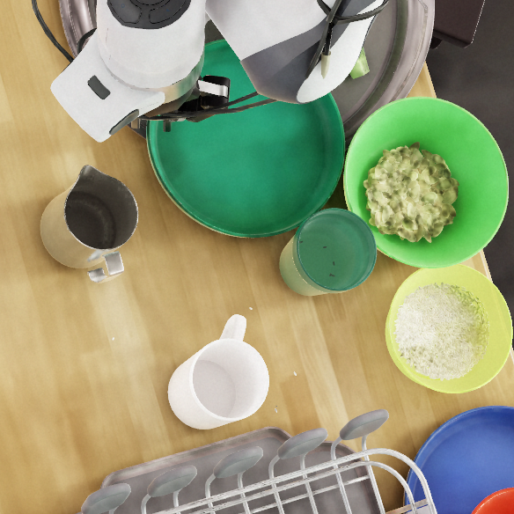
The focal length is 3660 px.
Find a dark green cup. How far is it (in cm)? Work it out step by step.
Location: (337, 265)
Edge pixels: (299, 226), (358, 285)
Apparent size = √((358 − 299)² + (285 − 226)²) = 83 px
Actual size ≈ 7.5 cm
Distance from the camera = focal length × actual size ÷ apparent size = 3660 × 7.5 ÷ 83 = 330.7 cm
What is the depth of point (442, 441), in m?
3.31
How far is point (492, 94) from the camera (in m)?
4.24
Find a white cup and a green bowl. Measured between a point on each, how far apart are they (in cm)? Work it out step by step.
White cup: pixel (226, 371), depth ≈ 325.5 cm
Green bowl: pixel (383, 129), depth ≈ 332.6 cm
Offset in the image plane ≈ 25.7 cm
Depth offset = 332.6 − 325.5 = 7.1 cm
Distance = √(offset in the image plane² + depth offset²) = √(25.7² + 7.1²) = 26.7 cm
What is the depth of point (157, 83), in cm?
299.7
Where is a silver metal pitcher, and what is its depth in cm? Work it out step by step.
Location: (81, 236)
Edge pixels: (51, 199), (125, 242)
Apparent size = √((125 − 51)² + (242 − 199)²) = 86 px
Actual size ≈ 7.8 cm
Distance from the camera = focal length × actual size ÷ apparent size = 3660 × 7.8 ÷ 86 = 332.0 cm
